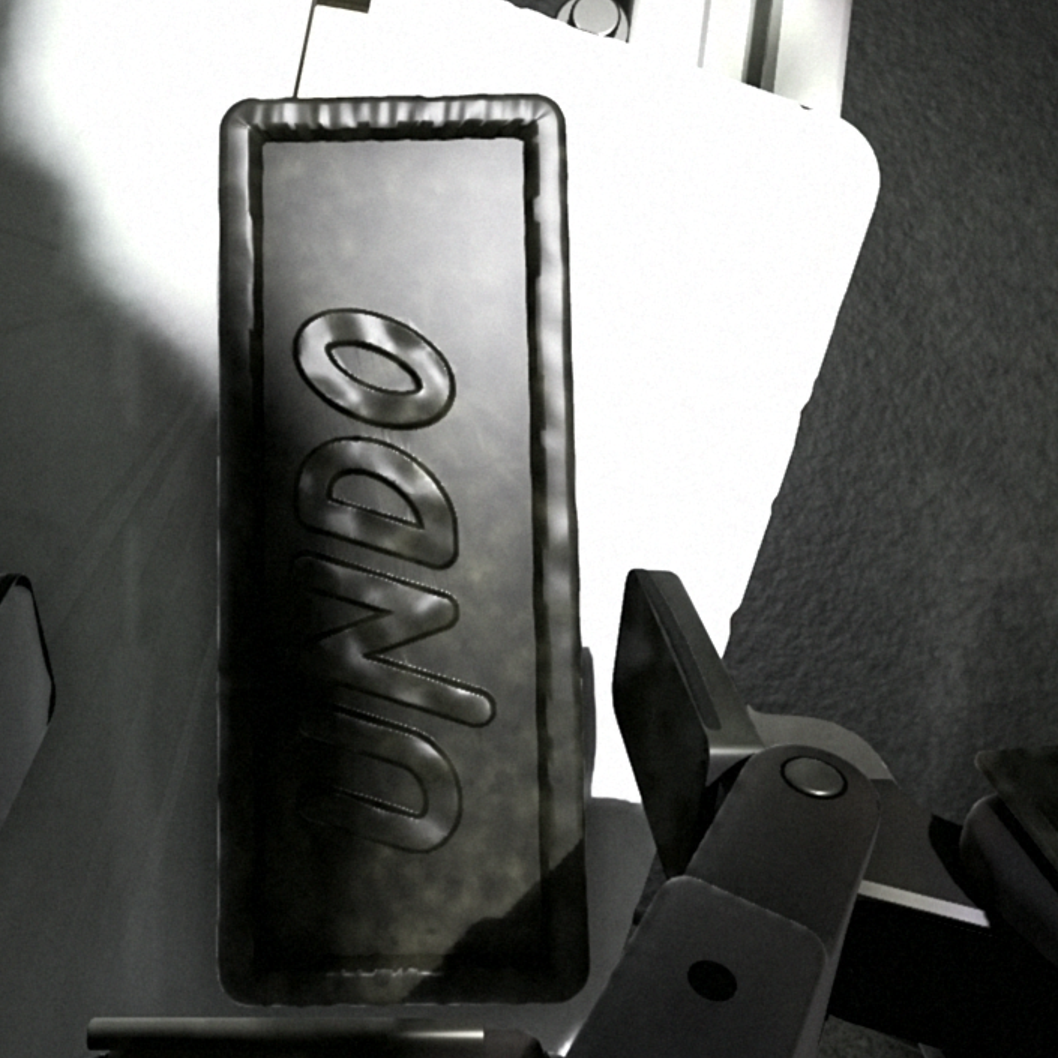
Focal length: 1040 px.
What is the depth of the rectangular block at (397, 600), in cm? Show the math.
Actual size ≈ 12.3 cm
Edge pixels: (389, 94), (404, 1005)
Apparent size = √((404 - 389)² + (1005 - 94)²) = 911 px
Depth = focal length × actual size / apparent size = 1040 × 12.3 / 911 = 14.0 cm
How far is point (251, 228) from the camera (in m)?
0.144
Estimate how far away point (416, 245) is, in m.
0.145
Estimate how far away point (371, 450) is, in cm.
14.2
